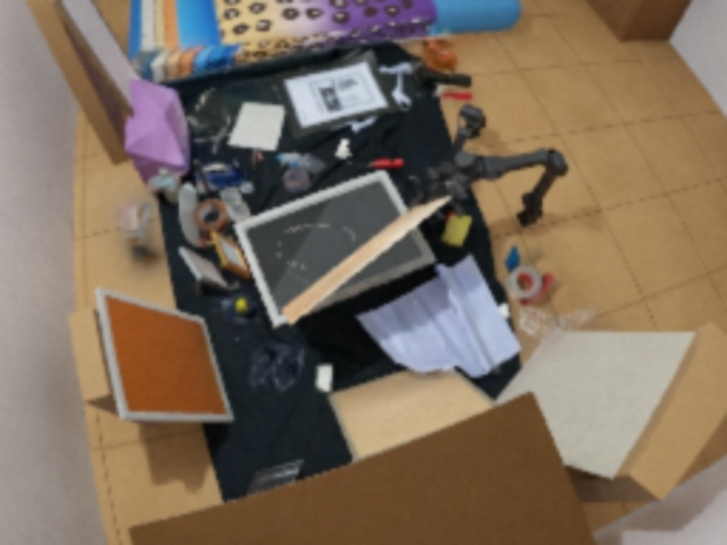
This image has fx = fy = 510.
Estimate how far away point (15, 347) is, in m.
1.22
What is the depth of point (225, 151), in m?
2.05
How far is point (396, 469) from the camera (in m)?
0.84
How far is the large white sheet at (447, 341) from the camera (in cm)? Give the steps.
Actual span ~ 34.2 cm
Endpoints: (415, 289), (466, 371)
Apparent span = sqrt((466 - 415)**2 + (371 - 289)**2) = 97 px
Distance = focal length * actual span / apparent span = 510 * 34.2 / 97 = 179.8 cm
